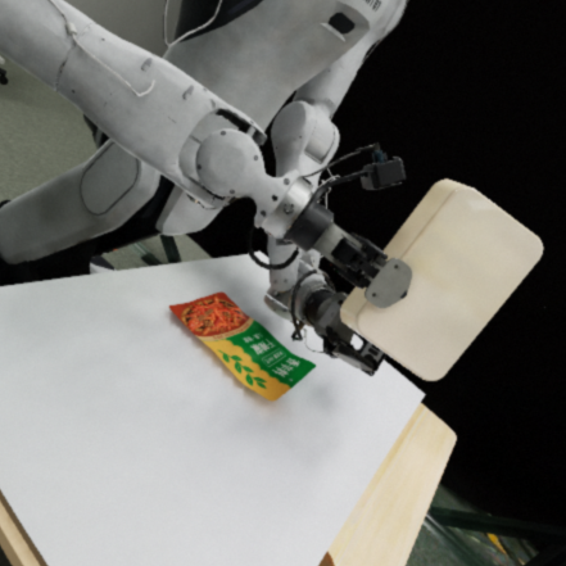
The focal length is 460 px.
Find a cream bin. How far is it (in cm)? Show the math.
Pixel: (456, 298)
Edge pixels: (386, 352), (498, 206)
Apparent span = √((498 - 386)² + (352 - 206)²) = 184 px
Physical span ≈ 20.9 cm
Distance from the camera = focal length × physical span / apparent span = 460 × 20.9 / 184 = 52.2 cm
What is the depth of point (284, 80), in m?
0.747
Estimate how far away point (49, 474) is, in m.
0.435
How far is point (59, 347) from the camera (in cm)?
57.1
